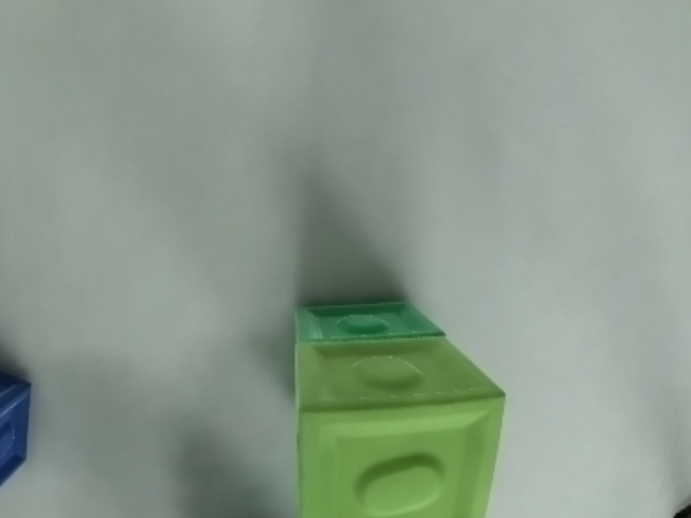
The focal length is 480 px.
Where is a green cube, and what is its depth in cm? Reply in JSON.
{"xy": [333, 324], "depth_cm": 19.1}
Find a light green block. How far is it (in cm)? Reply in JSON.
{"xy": [376, 464], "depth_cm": 11.0}
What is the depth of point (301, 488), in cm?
10.9
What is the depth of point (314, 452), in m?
0.11
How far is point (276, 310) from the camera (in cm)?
21.5
